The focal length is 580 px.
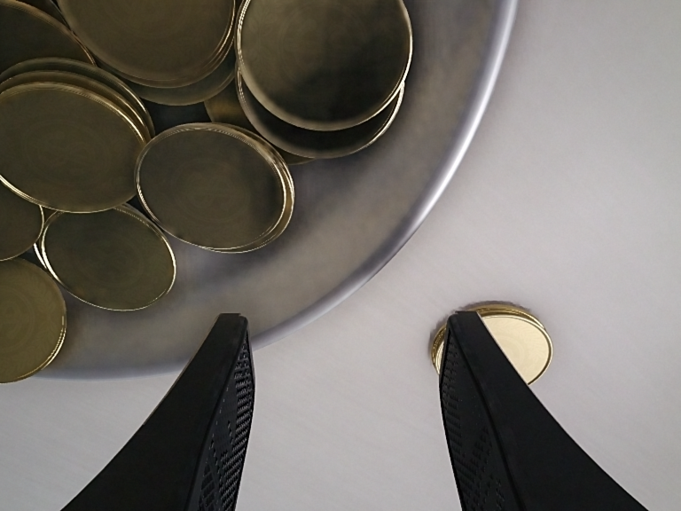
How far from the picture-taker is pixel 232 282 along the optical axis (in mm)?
151

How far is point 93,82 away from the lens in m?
0.114

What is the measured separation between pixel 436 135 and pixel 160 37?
0.057m

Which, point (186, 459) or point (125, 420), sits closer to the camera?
point (186, 459)

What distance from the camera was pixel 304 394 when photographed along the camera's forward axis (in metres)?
0.183

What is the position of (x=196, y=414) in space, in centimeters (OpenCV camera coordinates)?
(-2.3, 2.5, 9.1)

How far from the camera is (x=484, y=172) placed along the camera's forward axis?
0.137 meters

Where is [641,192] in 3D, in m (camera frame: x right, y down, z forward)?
(0.072, -0.015, 0.139)

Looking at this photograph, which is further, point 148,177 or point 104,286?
point 104,286

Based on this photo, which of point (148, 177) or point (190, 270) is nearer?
point (148, 177)

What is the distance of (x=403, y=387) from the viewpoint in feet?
0.590

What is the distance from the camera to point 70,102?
4.51 inches

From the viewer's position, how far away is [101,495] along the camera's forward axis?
0.251 feet

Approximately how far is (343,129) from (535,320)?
0.261 ft

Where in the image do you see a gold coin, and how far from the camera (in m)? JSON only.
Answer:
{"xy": [97, 249], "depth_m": 0.144}

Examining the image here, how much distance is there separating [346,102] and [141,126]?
44 millimetres

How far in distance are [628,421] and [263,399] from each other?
0.386ft

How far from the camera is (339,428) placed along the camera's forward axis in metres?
0.192
